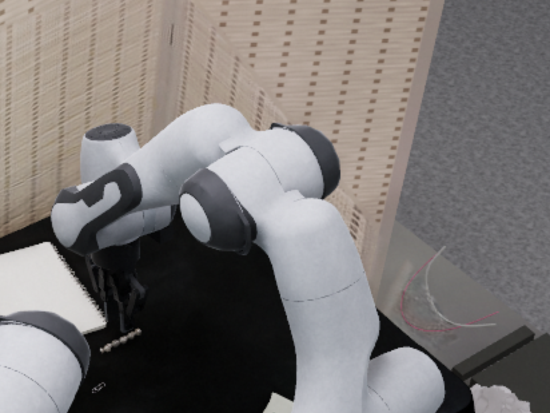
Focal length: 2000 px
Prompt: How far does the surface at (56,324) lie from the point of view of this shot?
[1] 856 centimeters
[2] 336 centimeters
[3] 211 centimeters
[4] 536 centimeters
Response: [3] 211 centimeters

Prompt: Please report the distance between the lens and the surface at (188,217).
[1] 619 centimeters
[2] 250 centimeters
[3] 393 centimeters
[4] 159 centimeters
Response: [2] 250 centimeters

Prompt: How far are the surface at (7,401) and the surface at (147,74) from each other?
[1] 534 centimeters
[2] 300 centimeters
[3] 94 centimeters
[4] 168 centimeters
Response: [4] 168 centimeters

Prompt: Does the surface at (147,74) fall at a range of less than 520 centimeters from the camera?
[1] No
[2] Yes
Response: [2] Yes

